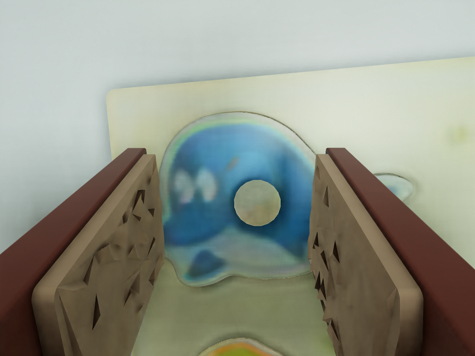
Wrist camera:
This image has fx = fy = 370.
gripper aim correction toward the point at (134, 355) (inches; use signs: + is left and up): (1.2, -2.4)
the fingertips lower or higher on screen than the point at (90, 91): lower
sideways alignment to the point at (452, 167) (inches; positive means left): -2.3
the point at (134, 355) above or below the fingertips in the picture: below
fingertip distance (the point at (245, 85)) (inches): 1.8
